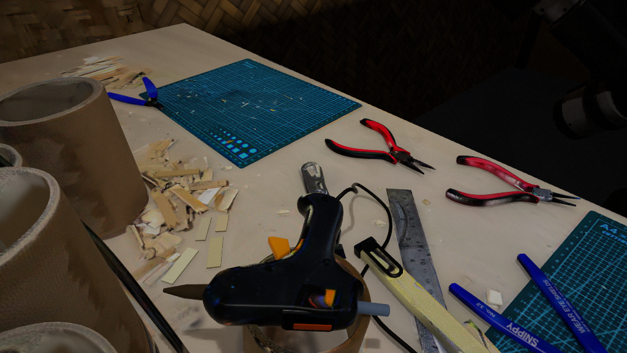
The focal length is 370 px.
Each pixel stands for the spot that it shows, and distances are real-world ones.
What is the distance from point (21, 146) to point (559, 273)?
449mm

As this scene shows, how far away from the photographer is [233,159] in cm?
45.3

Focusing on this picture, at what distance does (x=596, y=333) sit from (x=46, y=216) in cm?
34.9

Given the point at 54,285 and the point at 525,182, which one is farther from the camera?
the point at 525,182

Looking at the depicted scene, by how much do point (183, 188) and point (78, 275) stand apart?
0.235m

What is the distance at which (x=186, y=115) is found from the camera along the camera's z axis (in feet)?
1.802

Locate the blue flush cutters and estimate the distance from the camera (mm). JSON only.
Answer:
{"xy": [571, 315], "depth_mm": 269}

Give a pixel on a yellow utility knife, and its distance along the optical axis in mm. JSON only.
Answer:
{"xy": [428, 316], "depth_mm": 266}

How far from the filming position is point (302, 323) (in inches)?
8.27

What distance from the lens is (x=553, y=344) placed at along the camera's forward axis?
25.9cm

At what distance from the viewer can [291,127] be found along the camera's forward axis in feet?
1.679

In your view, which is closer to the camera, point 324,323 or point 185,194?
point 324,323

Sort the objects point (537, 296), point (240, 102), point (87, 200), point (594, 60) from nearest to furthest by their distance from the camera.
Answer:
point (537, 296) → point (87, 200) → point (594, 60) → point (240, 102)

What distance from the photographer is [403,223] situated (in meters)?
0.357

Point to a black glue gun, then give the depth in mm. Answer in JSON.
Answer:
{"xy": [315, 280], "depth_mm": 224}

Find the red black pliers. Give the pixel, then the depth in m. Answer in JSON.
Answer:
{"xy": [349, 152], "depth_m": 0.446}

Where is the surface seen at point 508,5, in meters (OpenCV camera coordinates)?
(0.247, -0.216, 0.465)

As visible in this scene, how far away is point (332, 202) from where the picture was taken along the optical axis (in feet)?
0.921

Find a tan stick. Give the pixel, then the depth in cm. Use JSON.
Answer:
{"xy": [216, 247], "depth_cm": 34.1}

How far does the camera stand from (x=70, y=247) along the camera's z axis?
6.69 inches

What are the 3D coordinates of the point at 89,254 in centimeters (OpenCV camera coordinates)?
(-11.3, 3.9, 18.5)

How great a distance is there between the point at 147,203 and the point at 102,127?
4.11 inches
